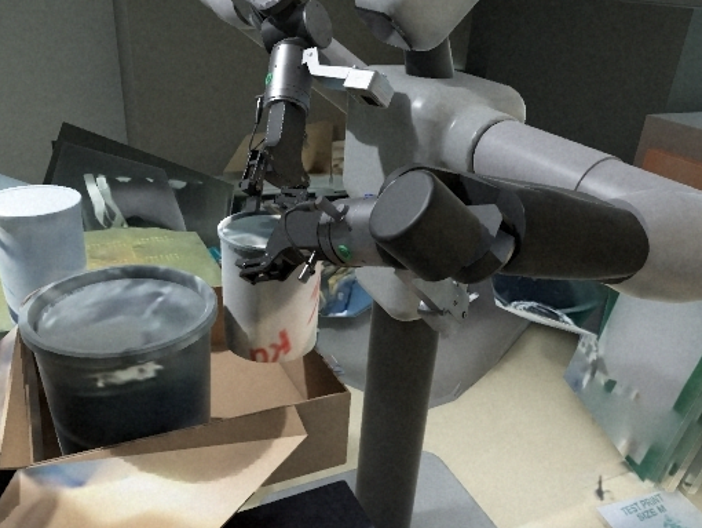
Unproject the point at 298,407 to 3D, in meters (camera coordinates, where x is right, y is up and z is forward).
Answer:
(-0.059, -0.159, 0.682)

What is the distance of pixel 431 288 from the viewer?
1.813ft

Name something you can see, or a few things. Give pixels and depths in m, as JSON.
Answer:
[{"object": "dark grey bucket", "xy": [149, 339], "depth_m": 0.613}, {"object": "cardboard box", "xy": [185, 503], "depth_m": 0.568}]

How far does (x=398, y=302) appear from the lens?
3.313 ft

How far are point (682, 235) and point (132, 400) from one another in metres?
0.507

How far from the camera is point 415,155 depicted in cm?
86.7

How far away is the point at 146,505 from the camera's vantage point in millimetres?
562

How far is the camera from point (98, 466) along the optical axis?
1.894ft

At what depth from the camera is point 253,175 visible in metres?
0.705

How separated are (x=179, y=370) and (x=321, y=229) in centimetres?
22.5

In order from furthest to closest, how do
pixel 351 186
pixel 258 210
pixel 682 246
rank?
1. pixel 351 186
2. pixel 258 210
3. pixel 682 246

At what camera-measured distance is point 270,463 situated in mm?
613

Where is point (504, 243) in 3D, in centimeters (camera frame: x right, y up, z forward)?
(10.9, 1.4, 44.5)

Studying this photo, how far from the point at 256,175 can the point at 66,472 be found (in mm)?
361

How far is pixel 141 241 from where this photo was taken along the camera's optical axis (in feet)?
4.328

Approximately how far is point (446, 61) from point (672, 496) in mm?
1667

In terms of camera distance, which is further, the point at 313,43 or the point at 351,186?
the point at 351,186

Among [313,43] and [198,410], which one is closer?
[198,410]
